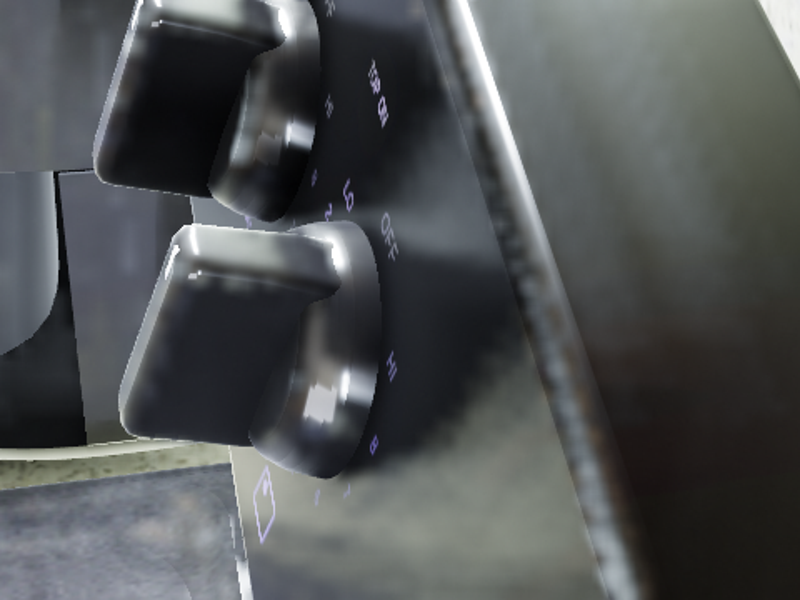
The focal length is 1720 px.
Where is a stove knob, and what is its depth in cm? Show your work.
Position in the image: (180, 132)
Edge pixels: (115, 70), (316, 118)
Span in the image = sqrt((316 - 115)**2 + (118 - 70)**2) = 207 px
True span ~ 4.5 cm
Distance from the camera = focal length * true span / span in the image = 1720 * 4.5 / 207 = 37.4 cm
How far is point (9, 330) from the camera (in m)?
0.628
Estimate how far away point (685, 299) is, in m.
0.268
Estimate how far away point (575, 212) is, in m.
0.279
